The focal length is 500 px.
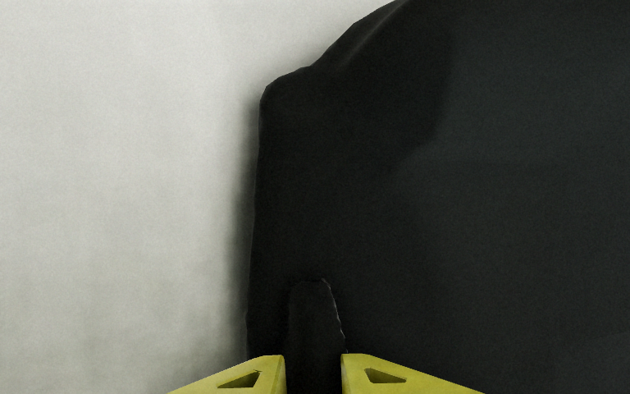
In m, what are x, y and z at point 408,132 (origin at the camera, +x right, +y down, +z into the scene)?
(0.019, -0.013, 0.102)

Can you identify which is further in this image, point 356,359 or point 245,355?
point 245,355

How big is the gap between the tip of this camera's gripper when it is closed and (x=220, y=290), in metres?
0.032

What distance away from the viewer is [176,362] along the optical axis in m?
0.112

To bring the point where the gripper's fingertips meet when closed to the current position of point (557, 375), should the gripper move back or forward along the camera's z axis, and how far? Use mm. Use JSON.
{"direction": "forward", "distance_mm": 28}

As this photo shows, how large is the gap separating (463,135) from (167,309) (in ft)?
0.243

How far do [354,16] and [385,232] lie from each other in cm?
7.0

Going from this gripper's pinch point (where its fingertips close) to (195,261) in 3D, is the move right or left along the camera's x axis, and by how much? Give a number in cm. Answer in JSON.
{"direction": "left", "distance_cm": 2.7}

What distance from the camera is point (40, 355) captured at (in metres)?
0.095

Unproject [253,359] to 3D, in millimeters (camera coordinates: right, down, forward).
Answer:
(-11, 28, 88)

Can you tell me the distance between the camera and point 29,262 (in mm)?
94

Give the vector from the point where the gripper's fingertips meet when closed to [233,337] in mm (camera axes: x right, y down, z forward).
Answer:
(-19, 0, 22)

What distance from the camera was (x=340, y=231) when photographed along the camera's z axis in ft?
0.343

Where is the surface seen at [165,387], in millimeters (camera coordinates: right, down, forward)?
(-33, 42, 110)

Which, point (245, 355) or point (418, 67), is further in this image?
point (245, 355)

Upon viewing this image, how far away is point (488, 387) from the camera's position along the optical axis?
11.8cm

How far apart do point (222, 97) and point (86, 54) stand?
0.100 feet

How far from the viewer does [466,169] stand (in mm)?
112

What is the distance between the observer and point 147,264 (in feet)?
0.353

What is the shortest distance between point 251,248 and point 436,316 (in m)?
0.044

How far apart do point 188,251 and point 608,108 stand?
102mm

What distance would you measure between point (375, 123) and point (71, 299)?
0.069 m

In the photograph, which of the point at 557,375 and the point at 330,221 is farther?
the point at 557,375

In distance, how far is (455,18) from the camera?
3.56 inches

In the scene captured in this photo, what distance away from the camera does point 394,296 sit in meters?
0.108
